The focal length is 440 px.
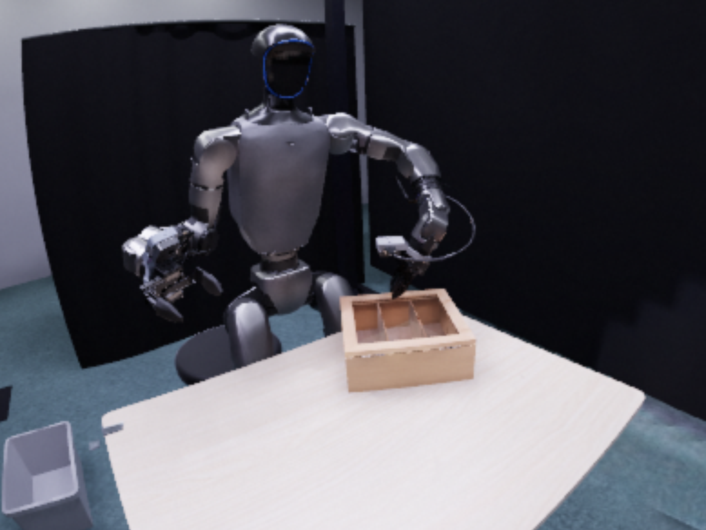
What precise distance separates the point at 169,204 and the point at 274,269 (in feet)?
4.182

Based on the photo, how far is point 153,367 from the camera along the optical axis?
1961 mm

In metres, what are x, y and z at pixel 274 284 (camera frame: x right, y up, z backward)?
(-0.178, -0.044, -0.989)

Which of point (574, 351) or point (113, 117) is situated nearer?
point (574, 351)

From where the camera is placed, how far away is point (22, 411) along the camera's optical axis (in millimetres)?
1557

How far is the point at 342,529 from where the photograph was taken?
1.566 ft

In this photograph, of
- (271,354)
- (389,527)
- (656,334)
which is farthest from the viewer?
(656,334)

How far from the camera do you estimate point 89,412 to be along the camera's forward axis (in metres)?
1.600

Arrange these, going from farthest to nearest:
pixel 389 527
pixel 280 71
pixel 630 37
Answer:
pixel 630 37
pixel 280 71
pixel 389 527

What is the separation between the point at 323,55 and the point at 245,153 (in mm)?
1733

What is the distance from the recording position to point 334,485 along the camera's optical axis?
21.63 inches

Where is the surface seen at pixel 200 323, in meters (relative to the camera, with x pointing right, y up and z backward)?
(-0.831, -0.323, -2.275)

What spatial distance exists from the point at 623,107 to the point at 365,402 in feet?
4.038

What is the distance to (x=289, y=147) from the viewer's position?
845 mm

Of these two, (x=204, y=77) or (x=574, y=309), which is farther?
(x=204, y=77)

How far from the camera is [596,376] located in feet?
2.342

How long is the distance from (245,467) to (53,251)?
1717 millimetres

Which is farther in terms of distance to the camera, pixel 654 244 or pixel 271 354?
pixel 654 244

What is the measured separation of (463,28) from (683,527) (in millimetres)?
2039

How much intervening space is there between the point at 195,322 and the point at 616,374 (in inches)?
79.81

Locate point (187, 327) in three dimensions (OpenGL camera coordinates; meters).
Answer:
(-0.890, -0.339, -2.230)

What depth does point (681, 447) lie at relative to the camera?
1.159m

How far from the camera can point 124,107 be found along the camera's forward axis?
173.6 centimetres
